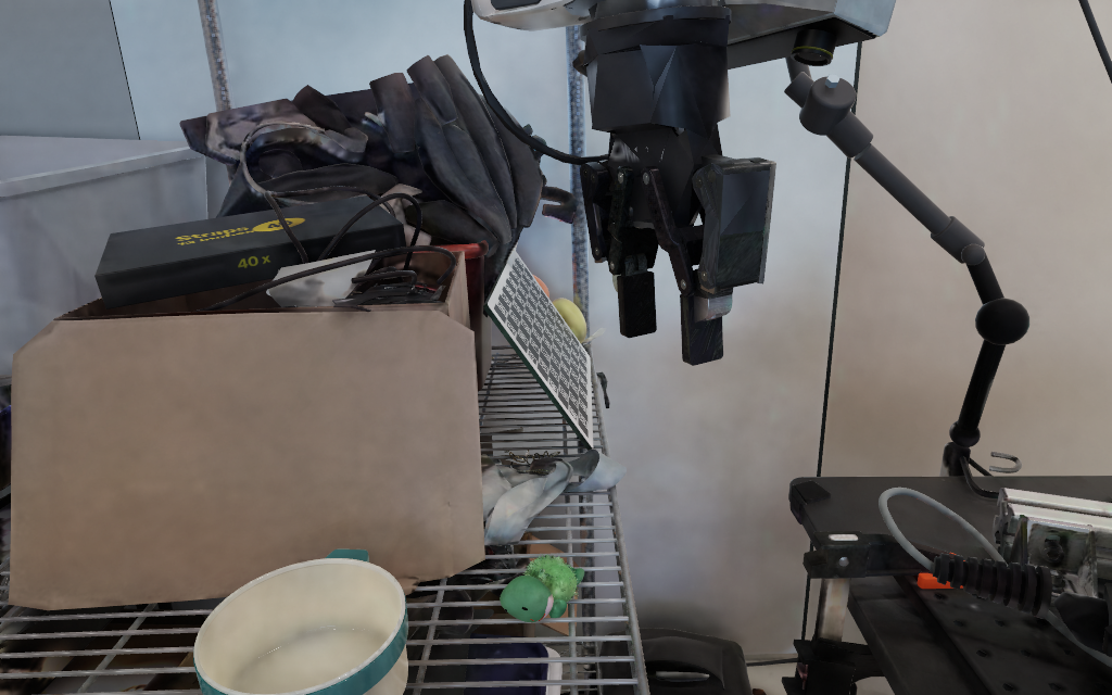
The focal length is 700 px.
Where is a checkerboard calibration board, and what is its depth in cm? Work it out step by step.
Location: (508, 303)
Edges: (497, 277), (591, 410)
Size in pixels = √((591 - 497)² + (410 - 277)²) = 163 px
True size ≈ 20.2 cm
Distance = focal length × true size / size in pixels = 700 × 20.2 / 163 = 86.7 cm
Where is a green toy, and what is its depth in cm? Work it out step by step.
Location: (546, 585)
Edges: (520, 619), (563, 560)
Size in pixels = √((563 - 520)² + (619 - 560)²) = 73 px
True size ≈ 5.8 cm
Distance = focal length × true size / size in pixels = 700 × 5.8 / 73 = 55.6 cm
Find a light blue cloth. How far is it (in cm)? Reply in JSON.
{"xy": [526, 495], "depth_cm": 64.7}
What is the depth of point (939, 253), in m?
1.166
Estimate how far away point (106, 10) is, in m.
1.043
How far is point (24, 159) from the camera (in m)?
1.093
